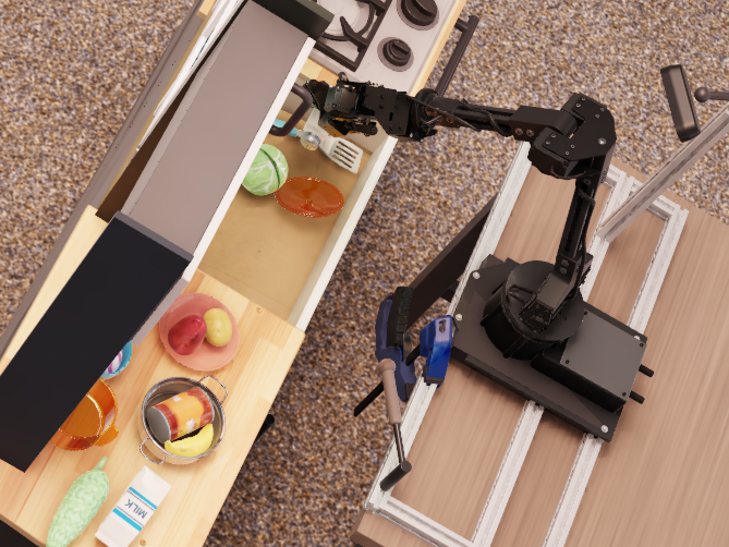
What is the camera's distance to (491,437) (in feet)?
10.294

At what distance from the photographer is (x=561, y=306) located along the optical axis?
10.054ft

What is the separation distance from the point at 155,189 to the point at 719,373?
104.4cm

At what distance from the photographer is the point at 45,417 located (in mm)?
2777

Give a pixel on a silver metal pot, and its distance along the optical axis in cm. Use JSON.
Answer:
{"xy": [162, 388], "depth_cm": 297.3}

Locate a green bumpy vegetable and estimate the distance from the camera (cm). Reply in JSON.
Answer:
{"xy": [63, 522], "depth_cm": 283.8}

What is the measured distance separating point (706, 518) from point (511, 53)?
1110mm

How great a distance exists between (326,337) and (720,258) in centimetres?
62.7

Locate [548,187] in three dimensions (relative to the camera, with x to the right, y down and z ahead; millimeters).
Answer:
(230, -107, 3332)

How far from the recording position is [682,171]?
3150 millimetres

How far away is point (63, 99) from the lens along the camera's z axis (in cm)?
374.3

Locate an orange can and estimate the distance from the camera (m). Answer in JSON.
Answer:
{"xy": [190, 414], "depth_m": 2.941}

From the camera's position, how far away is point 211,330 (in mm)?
3016

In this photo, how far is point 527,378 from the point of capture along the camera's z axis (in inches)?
123.85

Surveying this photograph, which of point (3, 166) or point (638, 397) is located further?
point (3, 166)

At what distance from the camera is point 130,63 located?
381.4 centimetres

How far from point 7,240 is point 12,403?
2.817 ft

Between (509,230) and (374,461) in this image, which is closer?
(509,230)

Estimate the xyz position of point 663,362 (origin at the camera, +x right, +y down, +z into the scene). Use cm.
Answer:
(36.8, 10.9, 328.5)

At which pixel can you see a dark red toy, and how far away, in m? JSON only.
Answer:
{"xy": [184, 331], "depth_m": 2.989}
